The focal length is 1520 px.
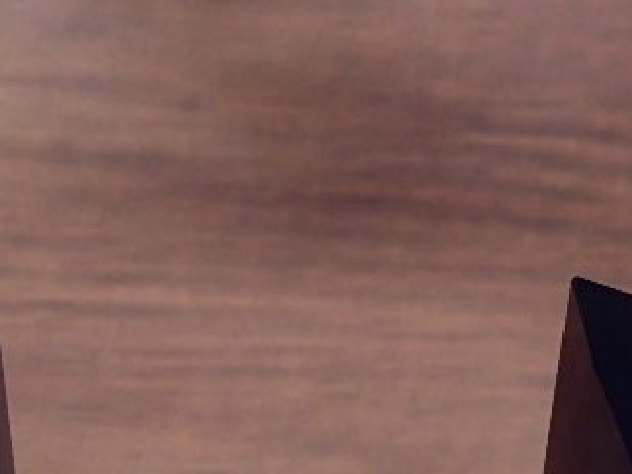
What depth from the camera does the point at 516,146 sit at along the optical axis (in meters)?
0.241

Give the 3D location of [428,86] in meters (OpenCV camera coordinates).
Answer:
(0.017, -0.023, 0.235)

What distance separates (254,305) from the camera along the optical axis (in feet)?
0.801

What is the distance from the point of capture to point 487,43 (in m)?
0.233

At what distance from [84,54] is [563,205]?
0.263 ft

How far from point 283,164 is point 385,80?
0.067 ft

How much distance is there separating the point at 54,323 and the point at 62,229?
1.6cm

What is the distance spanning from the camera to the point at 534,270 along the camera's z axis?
25.0 centimetres

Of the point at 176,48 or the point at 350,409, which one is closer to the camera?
the point at 176,48

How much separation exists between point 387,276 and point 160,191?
0.040 metres

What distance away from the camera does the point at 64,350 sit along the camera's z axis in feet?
0.793

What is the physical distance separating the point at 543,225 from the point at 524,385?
0.029 metres

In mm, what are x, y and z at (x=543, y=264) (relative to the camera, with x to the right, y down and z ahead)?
(37, 5, 250)

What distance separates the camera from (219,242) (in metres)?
0.239

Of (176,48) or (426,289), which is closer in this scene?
(176,48)

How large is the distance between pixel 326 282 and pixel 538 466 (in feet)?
0.175

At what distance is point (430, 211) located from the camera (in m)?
0.243

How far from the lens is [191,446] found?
25.2 cm

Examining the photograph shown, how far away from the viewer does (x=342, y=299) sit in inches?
9.69

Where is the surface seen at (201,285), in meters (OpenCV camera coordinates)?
(-0.018, 0.008, 0.241)
